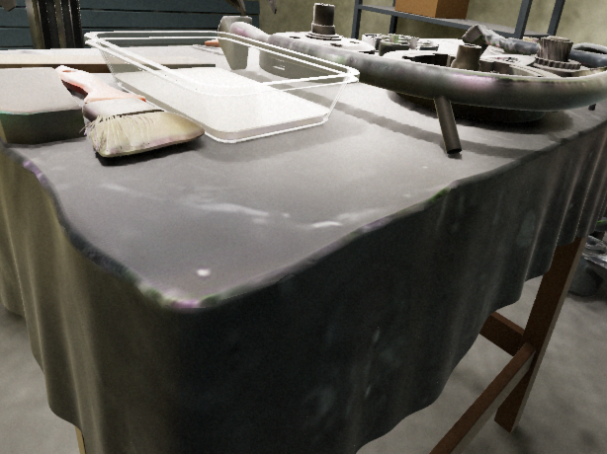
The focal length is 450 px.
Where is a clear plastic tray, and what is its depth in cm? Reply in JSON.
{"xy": [188, 86], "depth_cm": 23.1}
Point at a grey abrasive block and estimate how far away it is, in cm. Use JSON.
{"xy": [30, 118], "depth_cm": 22.2}
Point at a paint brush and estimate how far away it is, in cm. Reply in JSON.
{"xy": [140, 127], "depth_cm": 23.6}
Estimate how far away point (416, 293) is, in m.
0.244
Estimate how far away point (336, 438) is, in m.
0.227
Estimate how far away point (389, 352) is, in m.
0.246
